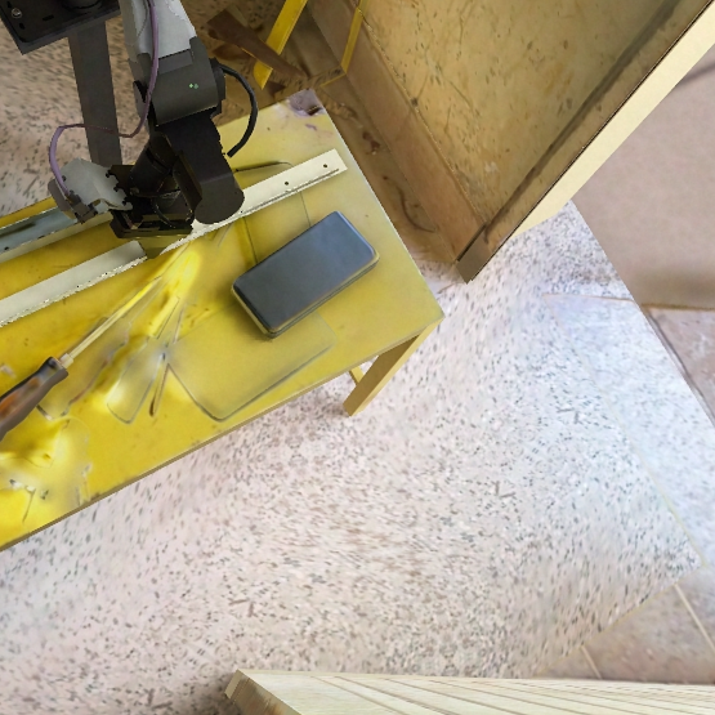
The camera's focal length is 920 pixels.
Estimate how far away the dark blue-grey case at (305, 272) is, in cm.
117.6
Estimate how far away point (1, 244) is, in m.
1.111
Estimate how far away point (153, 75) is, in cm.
87.2
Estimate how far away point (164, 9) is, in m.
0.857
